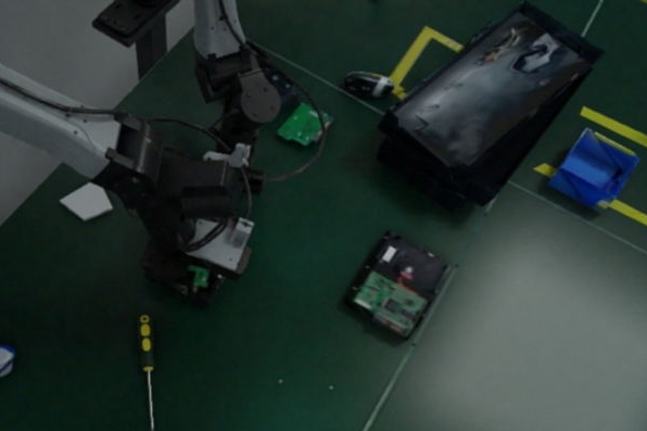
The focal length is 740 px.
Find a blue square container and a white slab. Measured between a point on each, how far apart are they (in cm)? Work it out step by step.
Blue square container: at (599, 165), depth ~ 123.0 cm
White slab: at (77, 201), depth ~ 111.7 cm
Offset in the image plane ~ 84.2 cm
Depth offset = 123.0 - 111.7 = 11.3 cm
Straight-line distance = sqrt(offset in the image plane**2 + depth offset**2) = sqrt(84.2**2 + 11.3**2) = 85.0 cm
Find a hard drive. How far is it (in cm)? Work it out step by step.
Pixel: (390, 303)
Opposite edges: (364, 265), (430, 304)
Apparent span = sqrt((430 - 364)**2 + (304 - 265)**2) = 77 px
Physical span ~ 10.9 cm
Depth = focal length * physical span / apparent span = 740 * 10.9 / 77 = 104.8 cm
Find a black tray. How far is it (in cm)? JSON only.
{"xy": [448, 128], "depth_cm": 114.9}
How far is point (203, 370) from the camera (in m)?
1.011
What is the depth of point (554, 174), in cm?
120.2
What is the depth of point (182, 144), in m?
1.190
